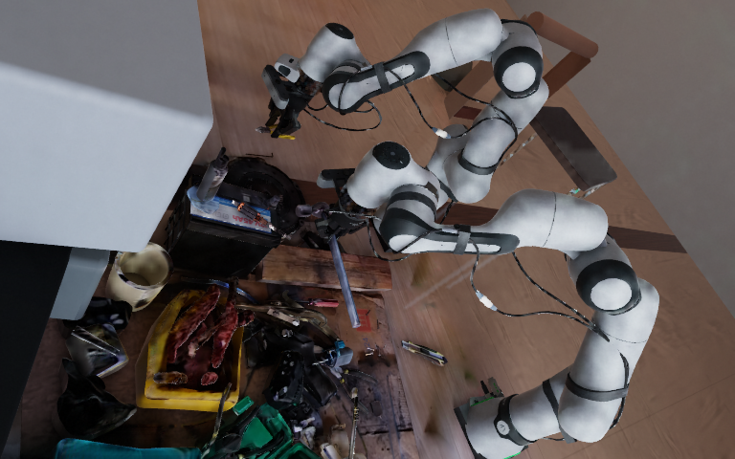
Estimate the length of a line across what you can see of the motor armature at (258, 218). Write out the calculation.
Actual size ≈ 14.0 cm
Edges: (232, 201), (290, 238)
Apparent size = √((290 − 232)² + (238 − 201)²) = 69 px
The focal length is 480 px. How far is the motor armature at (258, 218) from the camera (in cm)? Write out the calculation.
Distance = focal length × actual size / apparent size = 480 × 14.0 / 69 = 97.4 cm
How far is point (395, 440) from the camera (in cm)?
112.7
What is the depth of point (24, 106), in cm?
36.8
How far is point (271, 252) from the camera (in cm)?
113.5
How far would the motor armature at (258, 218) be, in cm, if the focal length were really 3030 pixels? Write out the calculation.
Distance = focal length × actual size / apparent size = 3030 × 14.0 / 69 = 614.8 cm
